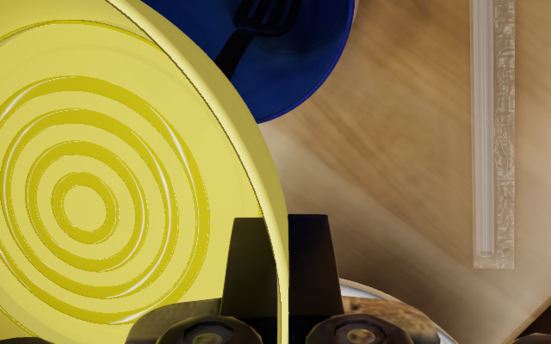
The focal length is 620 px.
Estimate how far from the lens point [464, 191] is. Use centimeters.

29.1 cm

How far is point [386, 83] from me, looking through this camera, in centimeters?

28.6 cm

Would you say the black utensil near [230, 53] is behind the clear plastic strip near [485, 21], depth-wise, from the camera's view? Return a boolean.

false

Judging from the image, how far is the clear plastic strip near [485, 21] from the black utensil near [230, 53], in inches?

4.4 in

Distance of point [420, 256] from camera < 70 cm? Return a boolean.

true

